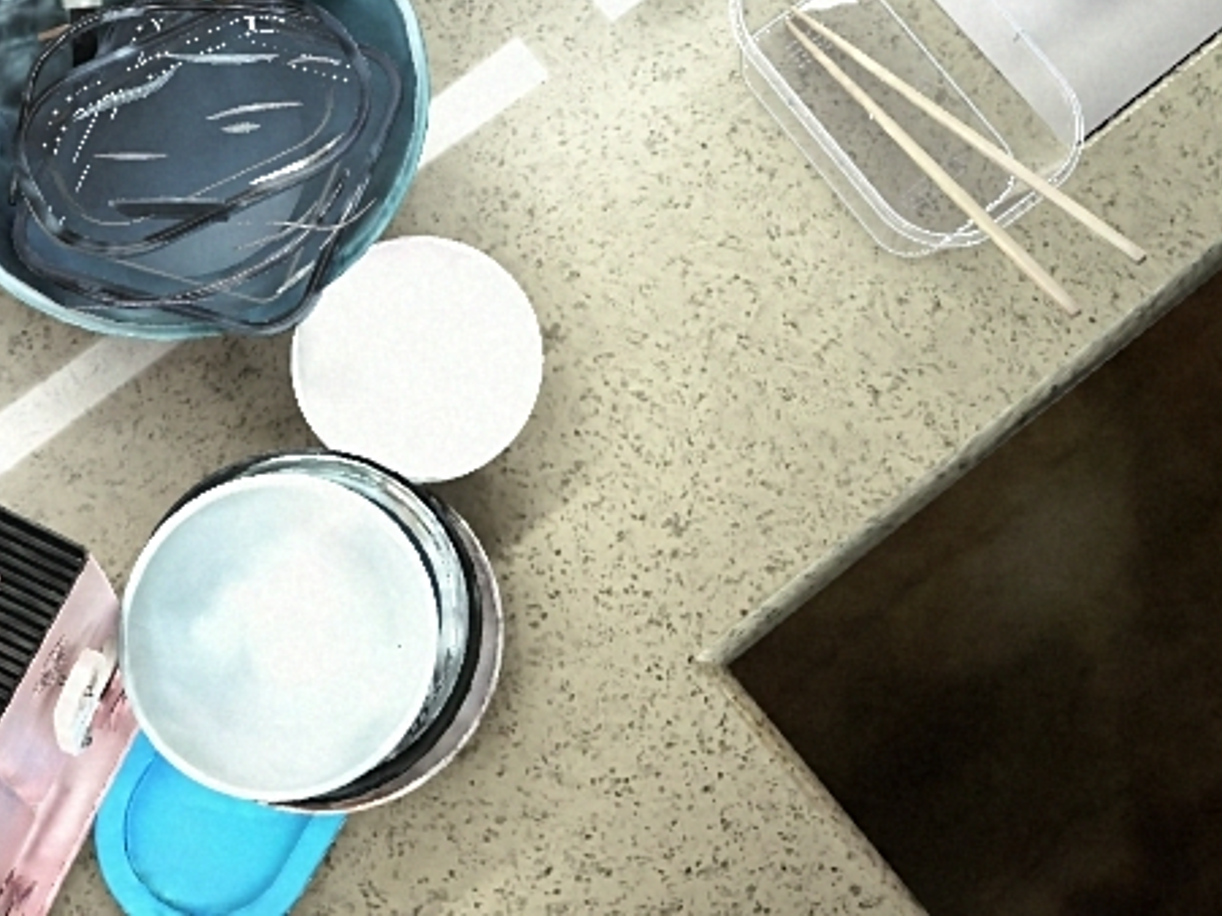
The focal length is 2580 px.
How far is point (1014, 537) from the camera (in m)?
2.224
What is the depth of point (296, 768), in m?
1.217
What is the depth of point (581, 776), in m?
1.291
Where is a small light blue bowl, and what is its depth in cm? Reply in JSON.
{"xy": [329, 662], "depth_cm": 125.4}
